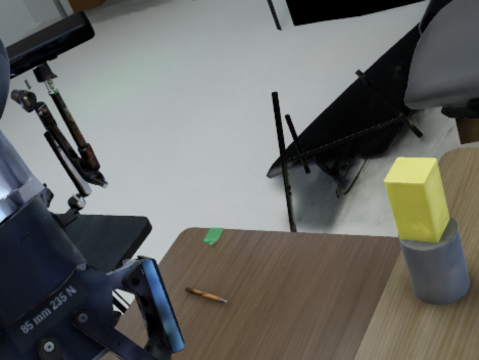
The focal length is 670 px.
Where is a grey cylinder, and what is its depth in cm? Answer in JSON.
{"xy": [436, 265], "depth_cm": 51.2}
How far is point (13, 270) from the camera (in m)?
0.36
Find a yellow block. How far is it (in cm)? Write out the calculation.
Location: (421, 223)
Opposite edges: (407, 157), (426, 241)
Size in pixels = sqrt((426 - 407)**2 + (241 - 157)**2) = 86 px
Real size ~ 6.6 cm
Distance = focal length * real size / size in pixels = 670 * 6.6 / 86 = 51.4 cm
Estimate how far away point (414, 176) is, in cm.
48.3
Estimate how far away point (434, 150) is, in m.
2.01
